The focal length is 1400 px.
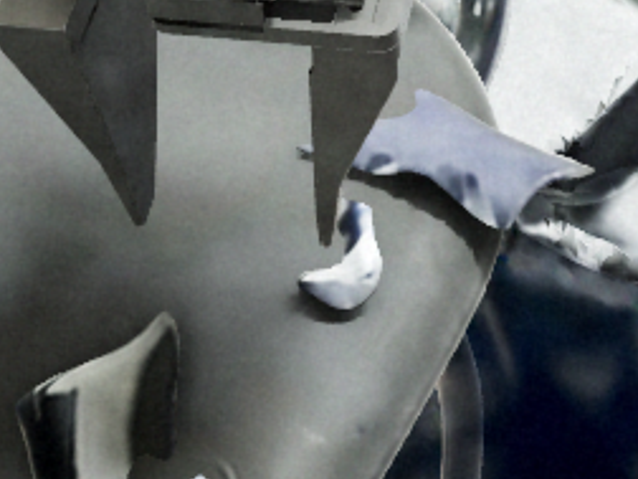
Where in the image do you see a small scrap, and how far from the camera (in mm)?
(358, 280), 490 mm

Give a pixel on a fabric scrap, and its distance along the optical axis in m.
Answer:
(100, 396), 0.460 m

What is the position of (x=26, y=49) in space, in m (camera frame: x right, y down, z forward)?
(-0.074, -0.048, 0.357)

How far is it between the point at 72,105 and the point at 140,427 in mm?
135

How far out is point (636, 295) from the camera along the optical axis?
0.728 meters

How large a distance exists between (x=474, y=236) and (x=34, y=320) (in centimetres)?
16.3

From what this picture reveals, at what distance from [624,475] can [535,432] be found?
0.066m

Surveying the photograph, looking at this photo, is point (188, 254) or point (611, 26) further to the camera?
point (611, 26)

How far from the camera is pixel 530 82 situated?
2.141 feet

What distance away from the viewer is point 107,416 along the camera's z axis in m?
0.459

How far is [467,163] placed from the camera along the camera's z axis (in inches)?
20.12

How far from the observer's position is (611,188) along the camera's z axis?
2.138ft

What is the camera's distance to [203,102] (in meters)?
0.565

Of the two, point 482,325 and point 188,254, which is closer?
point 188,254

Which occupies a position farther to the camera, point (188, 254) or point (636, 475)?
point (636, 475)

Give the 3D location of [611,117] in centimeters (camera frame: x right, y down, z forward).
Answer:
(13.2, -5.5, 63.9)

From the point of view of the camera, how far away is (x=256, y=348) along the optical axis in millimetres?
482

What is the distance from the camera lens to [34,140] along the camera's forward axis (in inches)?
21.99

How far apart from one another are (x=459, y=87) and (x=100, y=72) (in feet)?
0.743
